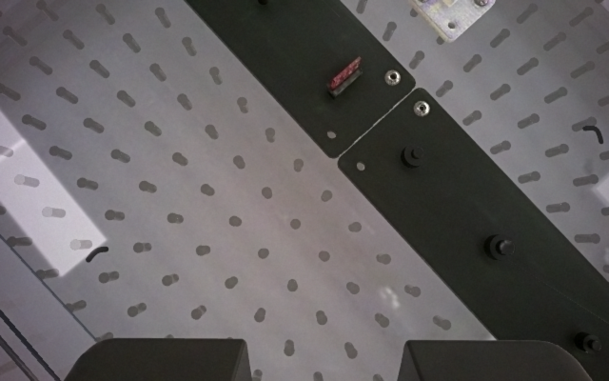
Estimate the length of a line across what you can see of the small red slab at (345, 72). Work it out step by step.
True size: about 2.1 cm
Opposite edges: (331, 86), (360, 60)
Apparent size = sqrt((360 - 331)^2 + (86 - 60)^2) = 39 px
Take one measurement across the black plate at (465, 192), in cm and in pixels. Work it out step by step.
True size: about 7.1 cm
Opposite edges: (451, 291), (538, 207)
Apparent size = sqrt((538 - 451)^2 + (291 - 207)^2) = 121 px
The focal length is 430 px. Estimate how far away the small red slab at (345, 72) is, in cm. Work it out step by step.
Distance = focal length * true size / apparent size = 430 * 2.1 / 39 = 23.2 cm
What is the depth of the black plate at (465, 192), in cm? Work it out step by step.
Distance = focal length * true size / apparent size = 430 * 7.1 / 121 = 25.2 cm
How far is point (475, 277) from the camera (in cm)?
24.1
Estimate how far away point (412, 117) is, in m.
0.250
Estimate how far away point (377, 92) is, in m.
0.251
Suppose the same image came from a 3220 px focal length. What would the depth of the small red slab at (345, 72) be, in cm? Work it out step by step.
Distance = focal length * true size / apparent size = 3220 * 2.1 / 39 = 173.4 cm
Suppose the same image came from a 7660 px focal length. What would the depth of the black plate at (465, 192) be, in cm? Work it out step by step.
Distance = focal length * true size / apparent size = 7660 * 7.1 / 121 = 449.5 cm
